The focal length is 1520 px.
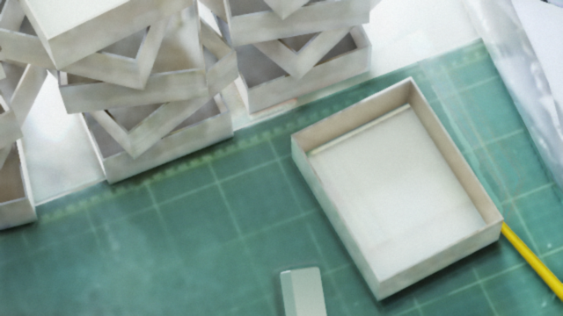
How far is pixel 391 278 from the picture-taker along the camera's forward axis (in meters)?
1.086

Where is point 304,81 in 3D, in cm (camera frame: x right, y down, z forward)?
(1.8, -5.9, 117.5)

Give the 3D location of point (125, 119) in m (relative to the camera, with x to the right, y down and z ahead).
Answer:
(-0.117, -0.029, 1.140)

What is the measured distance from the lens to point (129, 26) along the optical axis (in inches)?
40.40

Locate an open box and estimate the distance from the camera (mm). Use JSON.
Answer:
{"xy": [390, 235], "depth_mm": 1137}

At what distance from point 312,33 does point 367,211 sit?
0.144 m

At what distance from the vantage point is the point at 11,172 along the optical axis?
1168 millimetres

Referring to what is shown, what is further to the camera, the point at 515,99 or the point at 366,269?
the point at 515,99

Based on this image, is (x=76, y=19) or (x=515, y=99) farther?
(x=515, y=99)

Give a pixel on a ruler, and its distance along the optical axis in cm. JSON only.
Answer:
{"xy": [297, 290], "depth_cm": 112.0}

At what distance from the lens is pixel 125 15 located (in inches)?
39.84

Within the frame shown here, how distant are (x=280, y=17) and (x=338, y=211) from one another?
0.146 m

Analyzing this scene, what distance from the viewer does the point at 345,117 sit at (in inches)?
45.27

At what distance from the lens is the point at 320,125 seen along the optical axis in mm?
1141

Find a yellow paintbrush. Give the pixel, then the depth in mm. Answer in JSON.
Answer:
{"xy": [554, 281], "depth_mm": 1112}

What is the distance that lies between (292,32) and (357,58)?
0.251 ft

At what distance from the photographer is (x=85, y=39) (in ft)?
3.317

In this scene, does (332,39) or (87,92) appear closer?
(87,92)

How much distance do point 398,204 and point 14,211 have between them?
0.286m

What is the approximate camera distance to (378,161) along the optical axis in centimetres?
116.4
